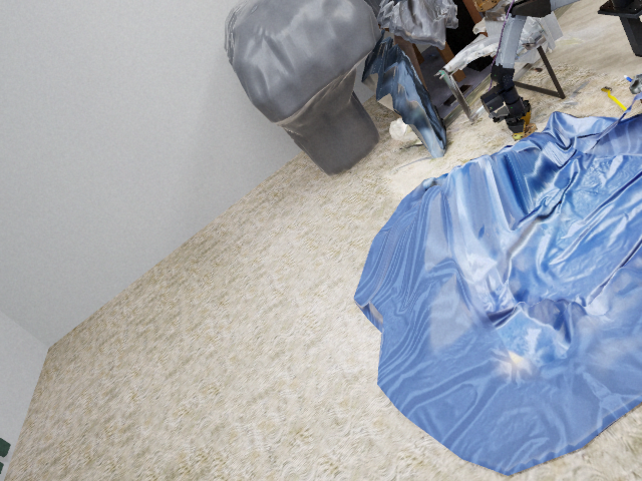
[request] From where the camera is, is the blue plastic tarp at pixel [526, 310] the more distant one compared to point [353, 161]? Format: JSON
[reply] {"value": false}
[request] For my depth test, please say which of point [318, 29] and point [414, 298] is the farther object. Format: JSON
[reply] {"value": "point [318, 29]"}
[request] Is point [620, 250] farther from the camera than point [384, 285], or is it the other way around? Format: JSON
[reply] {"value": "point [384, 285]"}
[request] What's the depth of point [569, 276] in this frame, in metres? A rough figure will do. Format: JSON
[reply] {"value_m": 1.6}
[request] Point [634, 377] closer than 3 m to the lens? Format: JSON
[reply] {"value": true}
